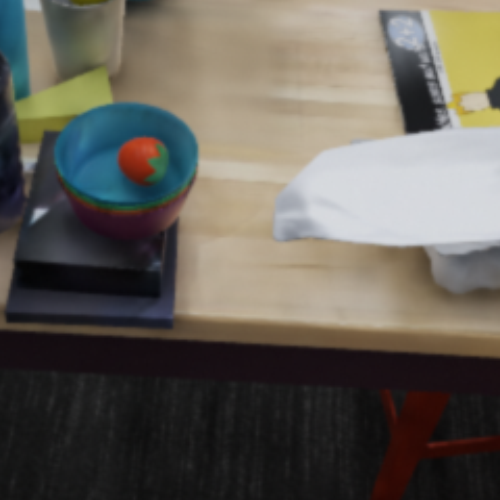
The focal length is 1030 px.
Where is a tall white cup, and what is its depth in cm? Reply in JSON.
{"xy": [78, 26], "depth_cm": 105.5}
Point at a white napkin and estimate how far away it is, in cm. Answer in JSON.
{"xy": [494, 182], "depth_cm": 92.7}
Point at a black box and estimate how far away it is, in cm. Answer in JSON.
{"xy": [46, 240], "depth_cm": 90.9}
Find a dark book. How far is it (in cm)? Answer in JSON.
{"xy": [105, 315], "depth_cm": 90.9}
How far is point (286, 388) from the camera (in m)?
2.081
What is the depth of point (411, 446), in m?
1.740
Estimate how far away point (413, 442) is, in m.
1.732
